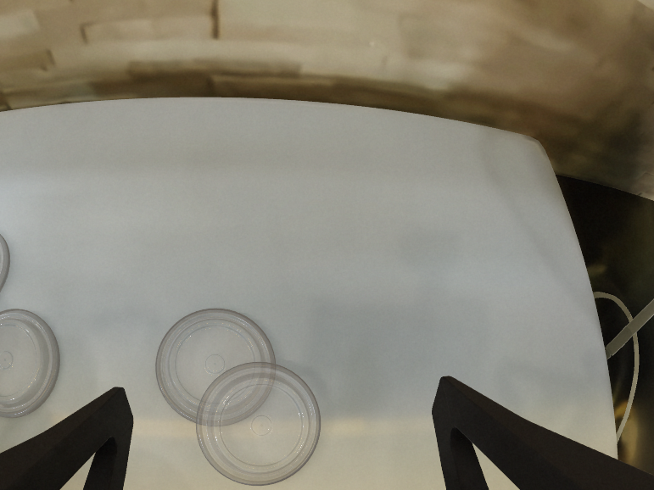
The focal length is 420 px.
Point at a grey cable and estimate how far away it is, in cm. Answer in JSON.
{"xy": [612, 347], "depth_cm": 36.9}
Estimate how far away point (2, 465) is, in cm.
6.4
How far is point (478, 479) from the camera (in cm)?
9.0
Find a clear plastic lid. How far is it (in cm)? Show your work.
Pixel: (226, 427)
Endpoints: (196, 423), (320, 423)
Size in pixels = 320 − 196 = 124 px
Real size ≈ 9.3 cm
Depth = focal length × real size ÷ size in pixels = 420 × 9.3 ÷ 124 = 31.5 cm
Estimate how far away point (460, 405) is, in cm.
9.3
